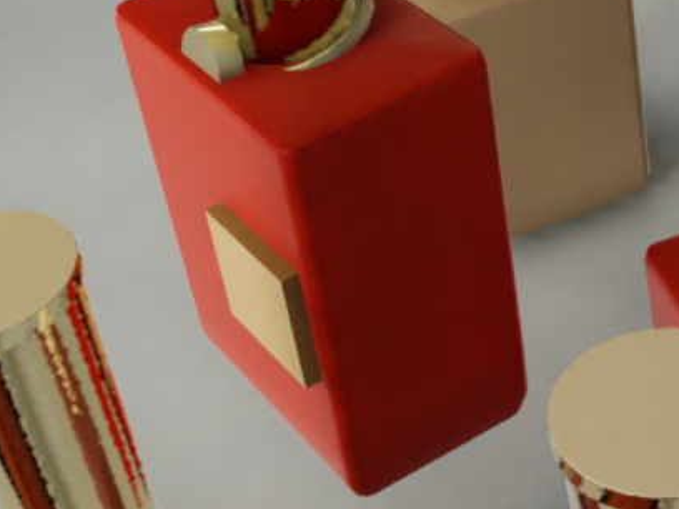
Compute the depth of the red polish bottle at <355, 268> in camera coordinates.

0.178 m

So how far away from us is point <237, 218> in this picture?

0.186 m

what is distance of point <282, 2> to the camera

0.174 m

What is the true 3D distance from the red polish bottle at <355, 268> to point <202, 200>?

0.023 m

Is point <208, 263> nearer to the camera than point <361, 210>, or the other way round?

point <361, 210>

